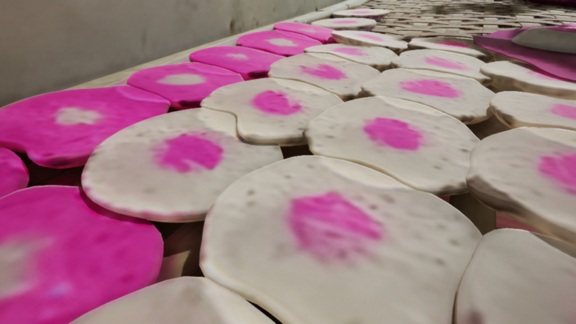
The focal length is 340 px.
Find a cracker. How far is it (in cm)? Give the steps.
Pixel: (379, 135)
Endpoints: (321, 113), (470, 164)
Apparent size = √((470 - 321)² + (164 - 113)²) = 157 px
Actual size ≈ 7.0 cm
Distance = focal length × actual size / apparent size = 340 × 7.0 / 157 = 15.2 cm
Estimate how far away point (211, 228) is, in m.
0.101
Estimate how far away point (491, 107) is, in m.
0.175
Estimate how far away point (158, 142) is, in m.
0.149
